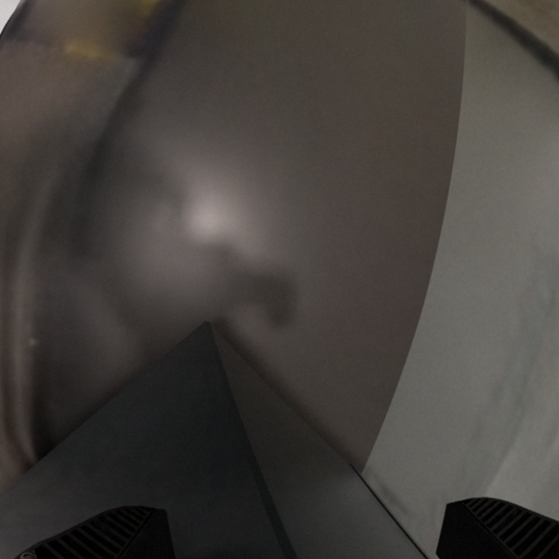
| the surface at (142,533) or the surface at (206,493) in front | the surface at (142,533) |
| range to the surface at (158,468) | 0.139 meters |
| depth reading for the surface at (223,455) | 0.122 meters |
| camera range to the surface at (227,416) | 0.144 meters |
